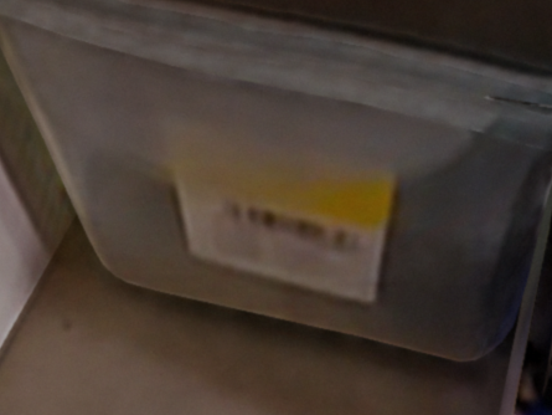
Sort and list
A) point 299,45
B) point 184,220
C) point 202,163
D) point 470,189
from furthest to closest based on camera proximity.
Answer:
point 184,220 → point 202,163 → point 470,189 → point 299,45

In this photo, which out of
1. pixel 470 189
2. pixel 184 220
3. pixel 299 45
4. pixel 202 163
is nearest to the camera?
pixel 299 45

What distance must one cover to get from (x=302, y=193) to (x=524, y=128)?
6.3cm

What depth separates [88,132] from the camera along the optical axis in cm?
23.1

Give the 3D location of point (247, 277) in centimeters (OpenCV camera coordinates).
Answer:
(-0.8, 2.0, 26.6)

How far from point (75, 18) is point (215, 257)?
93 millimetres

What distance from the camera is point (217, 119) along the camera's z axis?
20.6cm

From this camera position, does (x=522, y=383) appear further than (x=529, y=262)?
No

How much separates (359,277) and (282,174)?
46 mm

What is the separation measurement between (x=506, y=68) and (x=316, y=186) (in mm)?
60

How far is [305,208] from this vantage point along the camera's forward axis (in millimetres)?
225

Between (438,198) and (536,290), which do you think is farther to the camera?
(536,290)

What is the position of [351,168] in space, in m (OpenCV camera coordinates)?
(0.017, -0.009, 0.204)

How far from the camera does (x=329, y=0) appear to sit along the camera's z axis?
7.19 inches

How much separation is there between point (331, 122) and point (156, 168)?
0.192 ft

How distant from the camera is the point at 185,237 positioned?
0.258 metres

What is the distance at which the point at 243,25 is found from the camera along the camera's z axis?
17.7cm

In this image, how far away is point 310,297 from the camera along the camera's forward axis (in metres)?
0.265

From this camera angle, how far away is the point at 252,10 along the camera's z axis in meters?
0.179

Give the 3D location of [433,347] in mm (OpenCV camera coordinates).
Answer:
(46, 40, 268)

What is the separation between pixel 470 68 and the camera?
170 millimetres

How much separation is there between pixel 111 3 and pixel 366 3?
0.051m

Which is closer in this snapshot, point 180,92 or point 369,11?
point 369,11
